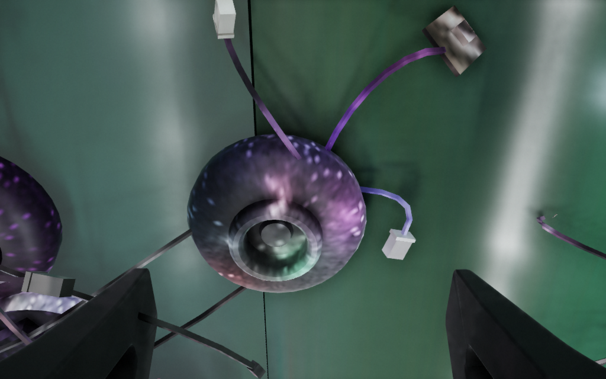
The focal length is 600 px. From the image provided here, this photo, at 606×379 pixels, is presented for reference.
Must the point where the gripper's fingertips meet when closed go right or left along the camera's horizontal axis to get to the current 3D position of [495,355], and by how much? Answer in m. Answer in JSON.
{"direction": "right", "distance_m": 0.029}

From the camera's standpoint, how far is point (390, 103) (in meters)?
0.134

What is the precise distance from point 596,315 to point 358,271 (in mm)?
71

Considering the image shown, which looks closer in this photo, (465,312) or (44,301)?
(465,312)

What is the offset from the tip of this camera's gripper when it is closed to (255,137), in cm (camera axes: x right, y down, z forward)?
(-1.0, -3.2, 1.5)

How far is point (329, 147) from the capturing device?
0.134 metres

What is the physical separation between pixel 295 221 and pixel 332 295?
0.147ft

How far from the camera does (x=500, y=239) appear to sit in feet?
0.509

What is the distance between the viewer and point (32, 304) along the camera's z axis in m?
0.146

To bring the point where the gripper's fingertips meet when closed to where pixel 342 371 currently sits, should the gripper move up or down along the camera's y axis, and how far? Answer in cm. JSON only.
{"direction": "down", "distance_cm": 3.6}

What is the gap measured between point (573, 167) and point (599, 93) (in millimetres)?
19

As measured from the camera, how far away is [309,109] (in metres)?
0.135

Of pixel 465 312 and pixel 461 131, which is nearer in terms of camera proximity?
pixel 465 312

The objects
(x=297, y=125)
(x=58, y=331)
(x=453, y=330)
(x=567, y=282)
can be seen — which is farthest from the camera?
(x=567, y=282)

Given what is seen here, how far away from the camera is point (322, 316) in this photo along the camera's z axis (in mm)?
170

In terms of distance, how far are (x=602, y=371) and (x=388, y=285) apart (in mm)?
90

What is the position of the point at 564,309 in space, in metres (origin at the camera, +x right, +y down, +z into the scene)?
(0.074, 0.034, 0.169)

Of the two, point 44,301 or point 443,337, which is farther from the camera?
point 443,337

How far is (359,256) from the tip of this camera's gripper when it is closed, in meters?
0.043

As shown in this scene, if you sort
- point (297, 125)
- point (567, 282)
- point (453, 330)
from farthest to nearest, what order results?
point (567, 282)
point (297, 125)
point (453, 330)

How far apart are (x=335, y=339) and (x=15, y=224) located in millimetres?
92

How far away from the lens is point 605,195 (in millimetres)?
148

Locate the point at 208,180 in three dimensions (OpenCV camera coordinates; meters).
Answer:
(-0.021, -0.002, 0.132)

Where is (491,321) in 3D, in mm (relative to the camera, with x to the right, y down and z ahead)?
(29, 20, 91)

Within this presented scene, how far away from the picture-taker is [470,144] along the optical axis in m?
0.140

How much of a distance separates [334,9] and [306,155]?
3.1cm

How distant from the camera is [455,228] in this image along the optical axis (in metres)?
0.153
